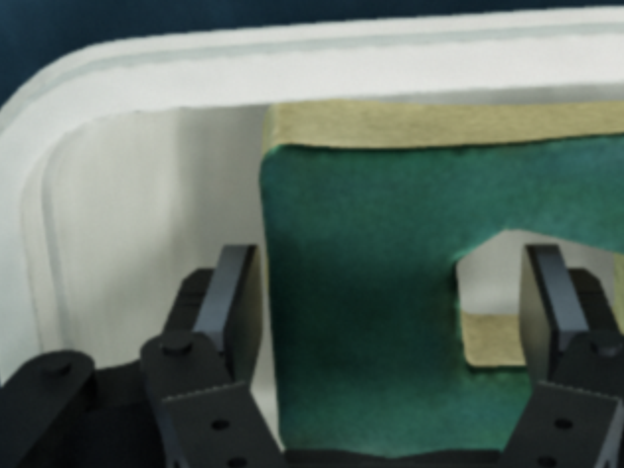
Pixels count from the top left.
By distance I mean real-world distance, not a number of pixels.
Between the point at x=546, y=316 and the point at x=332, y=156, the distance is 1.9 inches.
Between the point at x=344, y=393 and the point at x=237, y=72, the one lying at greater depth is the point at x=344, y=393.
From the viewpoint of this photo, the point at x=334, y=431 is 8.8 inches away.
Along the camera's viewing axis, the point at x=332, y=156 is 7.8 inches out.
